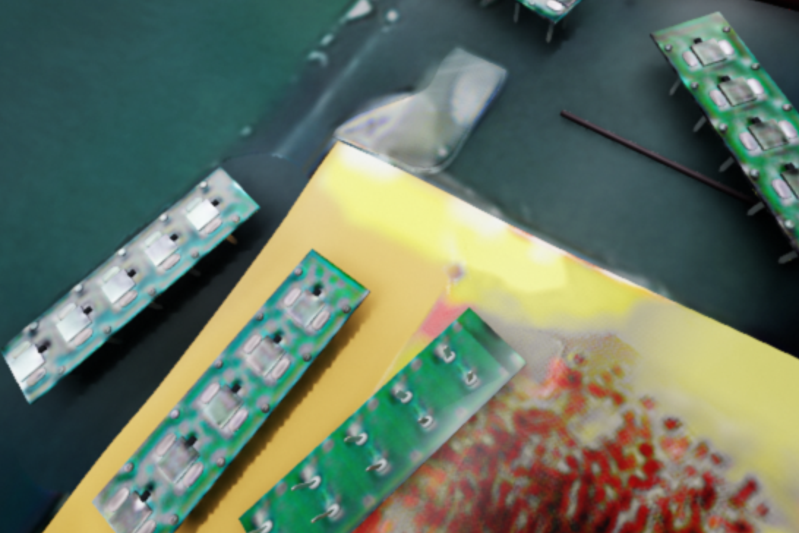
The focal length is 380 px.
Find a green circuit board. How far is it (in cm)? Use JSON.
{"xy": [280, 522], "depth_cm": 17.8}
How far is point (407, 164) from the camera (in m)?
0.238
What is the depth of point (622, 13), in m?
0.259
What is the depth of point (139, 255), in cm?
21.3
